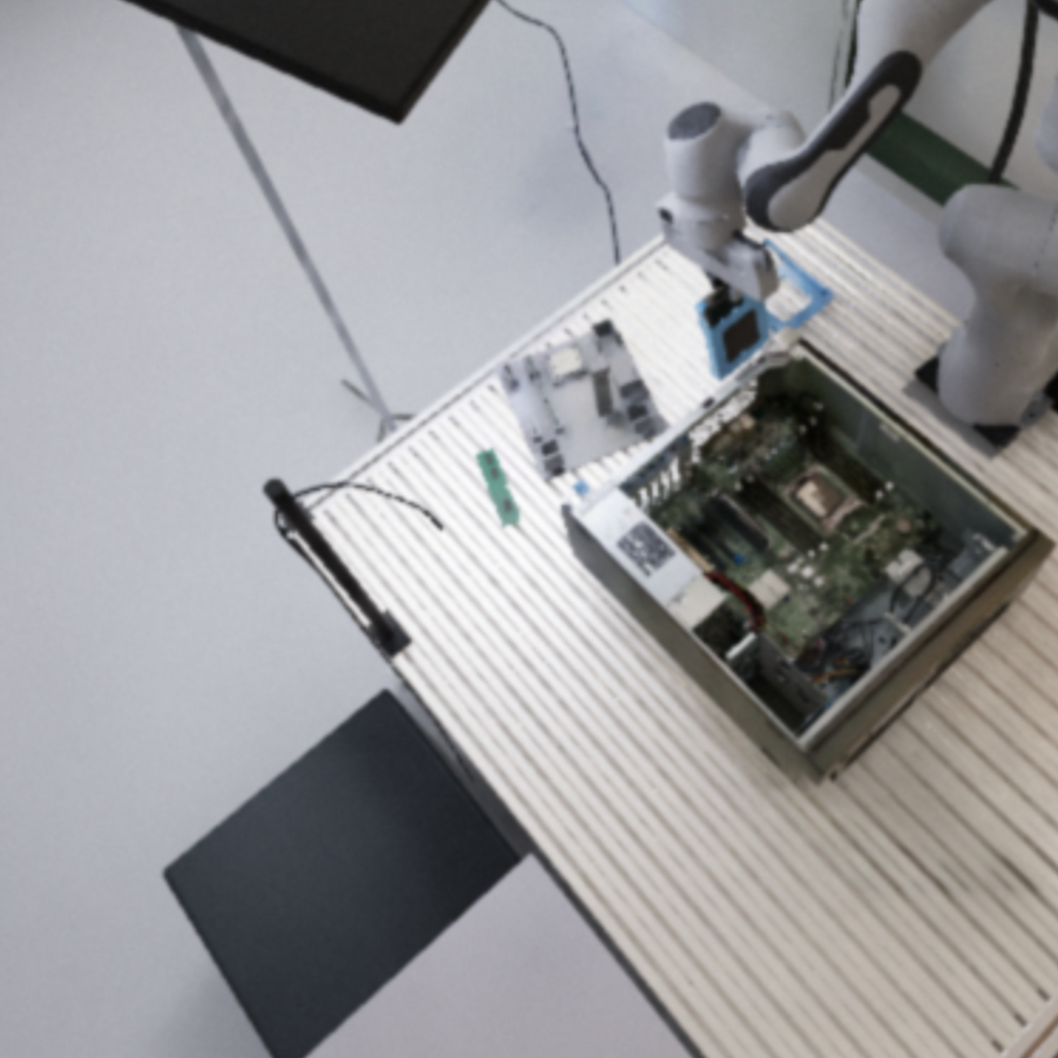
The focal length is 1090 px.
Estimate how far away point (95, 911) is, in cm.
219.4
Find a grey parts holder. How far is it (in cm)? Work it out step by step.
Position in the image: (611, 401)
Edges: (519, 425), (640, 373)
Span in pixels = sqrt((640 - 519)^2 + (425 - 373)^2) = 132 px
Real span: about 20.7 cm
Depth = focal length * real span / span in pixels = 1090 * 20.7 / 132 = 170.9 cm
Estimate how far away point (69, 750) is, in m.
2.362
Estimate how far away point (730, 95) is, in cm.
312.6
